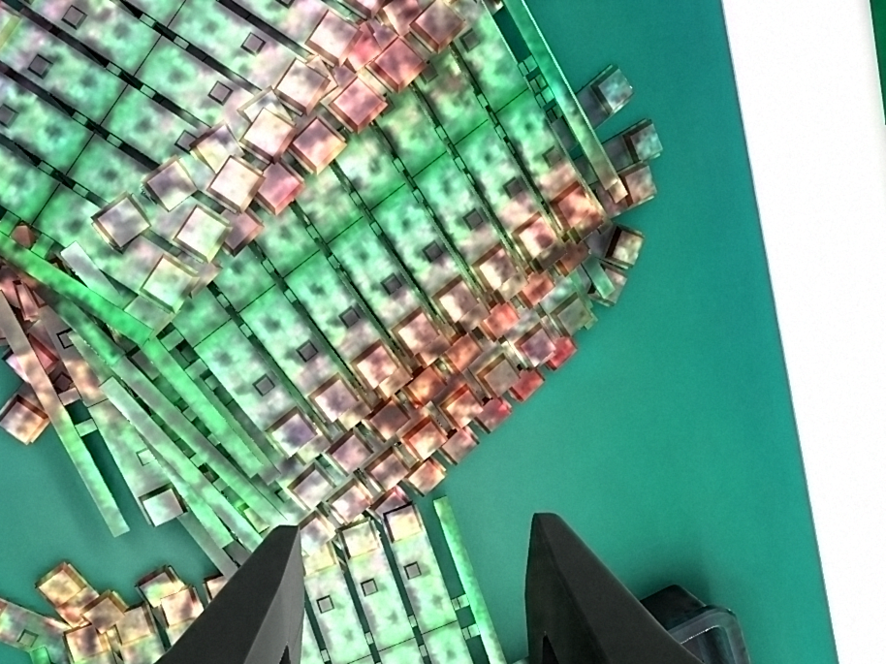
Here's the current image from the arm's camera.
So if I just push forward from here, do I pass within 1.6 cm of pixel <395, 387>? no
Give me the fingertip distance to the circuit board panel @ <346, 101>. 10.5 cm
What lateral offset do the fingertips have to make up to be aligned with pixel <690, 295>? right 7.5 cm
